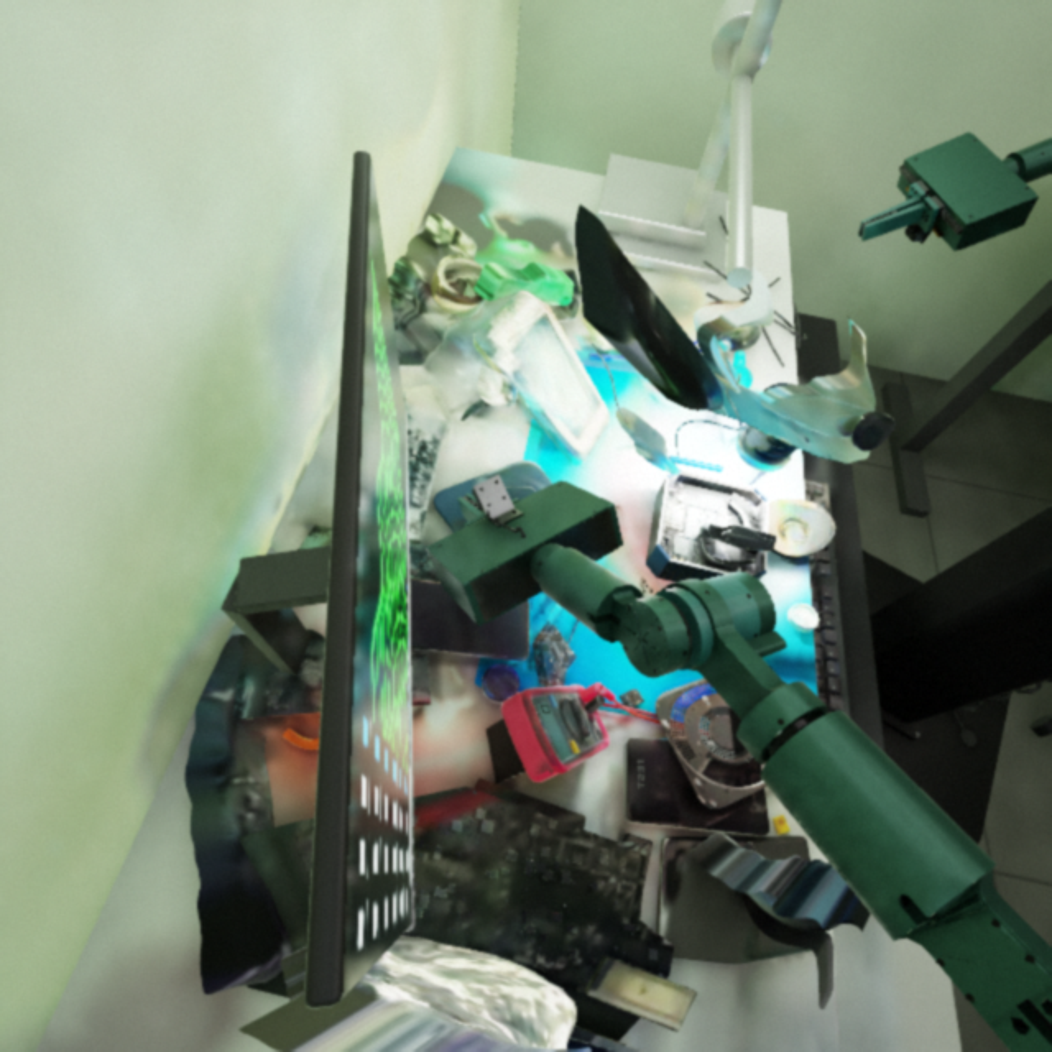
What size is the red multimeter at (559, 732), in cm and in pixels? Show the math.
Physical size ≈ 11.3 cm
Edges: (488, 738), (606, 729)
Size in the image = √((606 - 488)² + (738 - 729)²) = 118 px
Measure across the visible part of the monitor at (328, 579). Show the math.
Physical size ≈ 13.0 cm
Edges: (233, 581), (409, 579)
Size in the image = √((409 - 233)² + (581 - 579)²) = 176 px
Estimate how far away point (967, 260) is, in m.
1.666
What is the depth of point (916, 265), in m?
1.704
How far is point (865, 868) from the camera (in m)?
0.278
